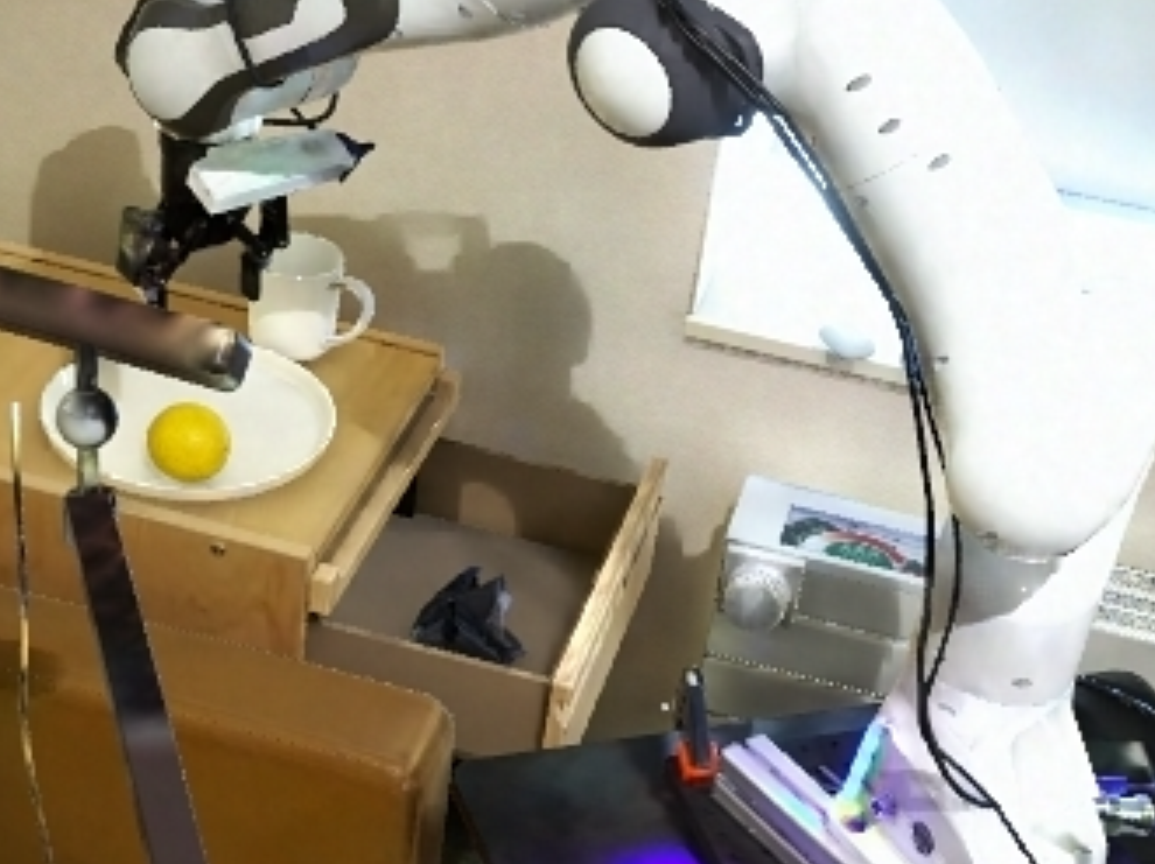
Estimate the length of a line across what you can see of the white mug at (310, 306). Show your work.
Physical span ≈ 11.3 cm
Edge pixels: (286, 356), (339, 250)
Span in pixels = √((339 − 286)² + (356 − 250)²) = 119 px
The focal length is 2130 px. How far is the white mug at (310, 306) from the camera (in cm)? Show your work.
Distance = focal length × physical span ÷ span in pixels = 2130 × 11.3 ÷ 119 = 202.3 cm
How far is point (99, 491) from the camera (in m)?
1.165
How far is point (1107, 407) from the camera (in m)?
1.221
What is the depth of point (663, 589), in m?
2.308
